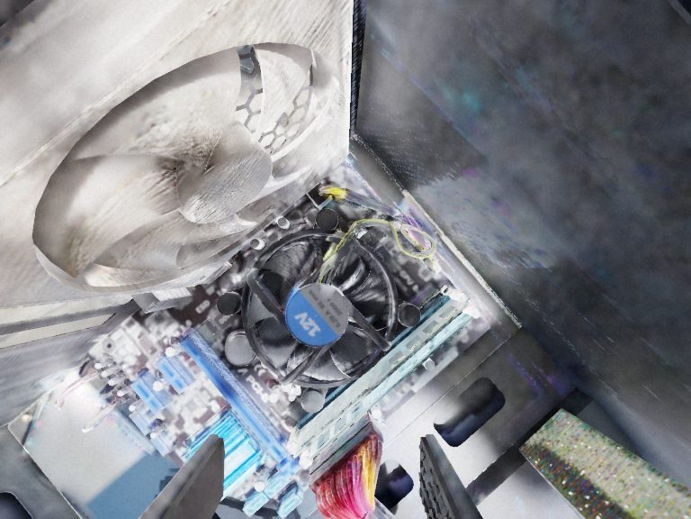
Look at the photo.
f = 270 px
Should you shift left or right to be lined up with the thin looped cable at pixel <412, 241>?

Right

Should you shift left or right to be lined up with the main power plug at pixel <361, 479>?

Right

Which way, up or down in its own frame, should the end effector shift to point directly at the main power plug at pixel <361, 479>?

Down

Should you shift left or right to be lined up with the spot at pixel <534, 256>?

Right

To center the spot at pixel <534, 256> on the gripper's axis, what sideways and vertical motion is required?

10.2 cm right, 8.8 cm up

